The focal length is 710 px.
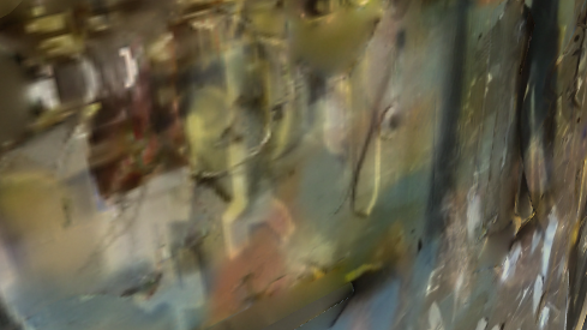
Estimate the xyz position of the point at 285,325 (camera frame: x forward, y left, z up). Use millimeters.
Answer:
(531, 6, -120)

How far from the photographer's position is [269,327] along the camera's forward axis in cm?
52.4

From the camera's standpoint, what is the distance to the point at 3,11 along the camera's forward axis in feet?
1.055

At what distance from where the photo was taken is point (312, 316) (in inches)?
21.47

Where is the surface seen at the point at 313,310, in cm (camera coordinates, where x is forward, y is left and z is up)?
(54.6, -1.6, -11.1)

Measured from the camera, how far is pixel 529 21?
0.588m

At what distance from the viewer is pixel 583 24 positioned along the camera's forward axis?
0.641 meters

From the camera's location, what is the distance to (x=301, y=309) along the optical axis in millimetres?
540

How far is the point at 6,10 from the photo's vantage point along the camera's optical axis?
1.058 ft

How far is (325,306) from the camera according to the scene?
0.553 meters

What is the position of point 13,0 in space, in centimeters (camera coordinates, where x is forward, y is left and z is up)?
(32.3, 12.7, 7.5)

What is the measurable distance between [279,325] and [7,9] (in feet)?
0.999

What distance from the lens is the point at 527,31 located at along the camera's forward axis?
594 mm
